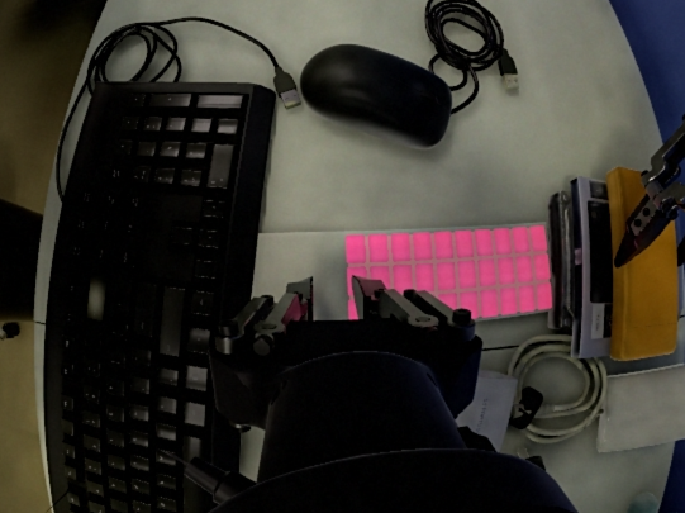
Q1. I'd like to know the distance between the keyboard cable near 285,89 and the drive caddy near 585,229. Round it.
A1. 24 cm

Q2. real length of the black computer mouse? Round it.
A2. 11 cm

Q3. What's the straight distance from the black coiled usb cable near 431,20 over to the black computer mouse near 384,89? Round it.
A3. 11 cm

